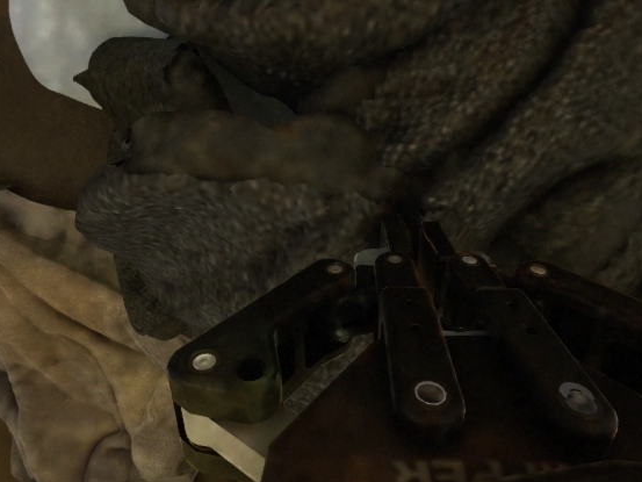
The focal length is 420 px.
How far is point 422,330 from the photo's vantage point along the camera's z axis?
89 millimetres

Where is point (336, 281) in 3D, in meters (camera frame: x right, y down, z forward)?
(0.004, 0.011, 0.116)

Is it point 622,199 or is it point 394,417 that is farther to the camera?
point 622,199

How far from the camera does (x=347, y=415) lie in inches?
3.04

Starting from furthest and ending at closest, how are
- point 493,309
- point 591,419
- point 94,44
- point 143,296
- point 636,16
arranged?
point 143,296
point 94,44
point 636,16
point 493,309
point 591,419

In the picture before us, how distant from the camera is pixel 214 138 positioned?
0.15m

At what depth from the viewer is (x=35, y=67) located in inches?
14.33

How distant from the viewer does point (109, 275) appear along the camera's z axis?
0.52 m

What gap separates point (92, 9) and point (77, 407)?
1.932 feet

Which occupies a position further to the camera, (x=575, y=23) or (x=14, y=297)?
(x=14, y=297)

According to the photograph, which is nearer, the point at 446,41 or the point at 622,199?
the point at 446,41

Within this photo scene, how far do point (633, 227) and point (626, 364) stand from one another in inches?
3.70

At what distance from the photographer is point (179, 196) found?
16.2 cm

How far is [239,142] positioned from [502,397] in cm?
11.7

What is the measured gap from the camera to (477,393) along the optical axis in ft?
0.27

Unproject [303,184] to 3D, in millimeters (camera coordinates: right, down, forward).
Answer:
(-7, -22, 162)

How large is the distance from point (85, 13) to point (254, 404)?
0.876 ft

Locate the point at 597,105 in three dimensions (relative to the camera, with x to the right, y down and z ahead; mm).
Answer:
(99, -49, 147)

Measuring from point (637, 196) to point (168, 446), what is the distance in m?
0.61

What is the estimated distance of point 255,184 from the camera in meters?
0.16

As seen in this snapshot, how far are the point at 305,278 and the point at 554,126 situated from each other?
10.6 centimetres

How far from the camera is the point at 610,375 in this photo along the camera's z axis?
10.9 cm

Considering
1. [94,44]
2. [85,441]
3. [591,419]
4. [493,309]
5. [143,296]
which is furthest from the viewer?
[85,441]
